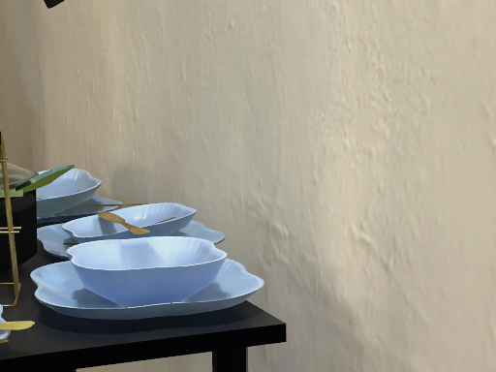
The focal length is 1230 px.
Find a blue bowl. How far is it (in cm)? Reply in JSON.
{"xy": [184, 263], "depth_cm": 144.1}
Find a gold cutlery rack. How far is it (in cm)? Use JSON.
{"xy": [2, 150], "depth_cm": 138.4}
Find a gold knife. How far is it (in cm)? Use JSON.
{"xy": [30, 324], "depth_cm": 118.2}
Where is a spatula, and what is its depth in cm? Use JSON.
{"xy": [36, 181], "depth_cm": 150.4}
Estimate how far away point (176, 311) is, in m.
1.288
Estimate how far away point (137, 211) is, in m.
1.760
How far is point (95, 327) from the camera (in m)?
1.283
